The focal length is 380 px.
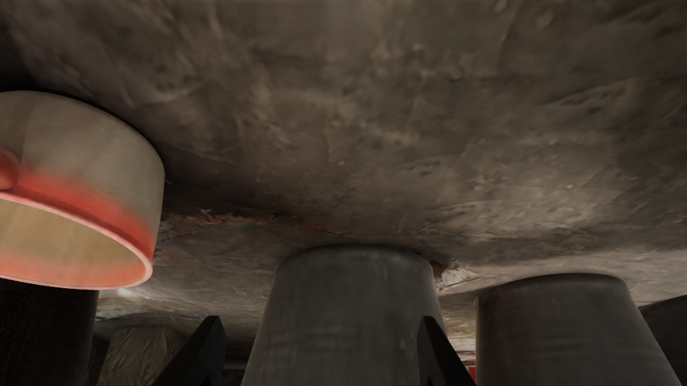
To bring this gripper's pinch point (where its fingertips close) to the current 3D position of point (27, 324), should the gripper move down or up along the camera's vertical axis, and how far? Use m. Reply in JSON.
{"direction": "down", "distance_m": 0.097}

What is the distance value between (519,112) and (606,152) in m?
0.10

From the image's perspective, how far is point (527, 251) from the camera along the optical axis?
49.2 cm

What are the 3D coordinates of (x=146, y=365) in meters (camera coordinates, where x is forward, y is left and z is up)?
(0.835, 0.438, -0.385)

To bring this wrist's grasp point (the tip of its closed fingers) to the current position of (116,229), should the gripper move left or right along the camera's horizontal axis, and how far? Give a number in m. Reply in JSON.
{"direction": "left", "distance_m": 0.145}

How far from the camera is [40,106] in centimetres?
25.1

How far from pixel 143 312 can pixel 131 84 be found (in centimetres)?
70.8

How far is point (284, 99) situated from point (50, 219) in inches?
10.10

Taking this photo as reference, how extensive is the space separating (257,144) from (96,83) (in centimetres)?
11.9

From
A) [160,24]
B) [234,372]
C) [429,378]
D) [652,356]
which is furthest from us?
[234,372]

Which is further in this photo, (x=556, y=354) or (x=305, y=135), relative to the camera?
(x=556, y=354)

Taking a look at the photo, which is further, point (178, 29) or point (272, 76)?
point (272, 76)

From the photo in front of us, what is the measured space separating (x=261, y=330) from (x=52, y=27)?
0.37 m

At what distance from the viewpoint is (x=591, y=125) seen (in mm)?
291

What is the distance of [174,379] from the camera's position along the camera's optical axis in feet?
0.28

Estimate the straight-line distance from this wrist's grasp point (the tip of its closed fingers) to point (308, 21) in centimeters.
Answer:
17.8

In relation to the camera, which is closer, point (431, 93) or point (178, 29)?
point (178, 29)

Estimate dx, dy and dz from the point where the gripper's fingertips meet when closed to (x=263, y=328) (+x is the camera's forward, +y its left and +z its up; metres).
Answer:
(0.348, 0.092, -0.126)

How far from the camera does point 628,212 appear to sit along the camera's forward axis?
1.315 feet

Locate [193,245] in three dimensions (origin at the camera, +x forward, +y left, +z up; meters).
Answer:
(0.484, 0.193, -0.068)

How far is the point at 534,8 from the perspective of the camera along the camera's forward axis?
212mm

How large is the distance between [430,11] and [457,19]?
18 millimetres

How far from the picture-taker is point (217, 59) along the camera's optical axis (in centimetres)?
24.4

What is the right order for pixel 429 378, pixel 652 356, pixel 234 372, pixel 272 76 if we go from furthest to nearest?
pixel 234 372
pixel 652 356
pixel 272 76
pixel 429 378

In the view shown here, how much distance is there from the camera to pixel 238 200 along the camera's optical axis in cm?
39.0

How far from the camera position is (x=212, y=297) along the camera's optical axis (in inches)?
26.27

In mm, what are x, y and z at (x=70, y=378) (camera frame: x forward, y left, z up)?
(426, 309, -211)
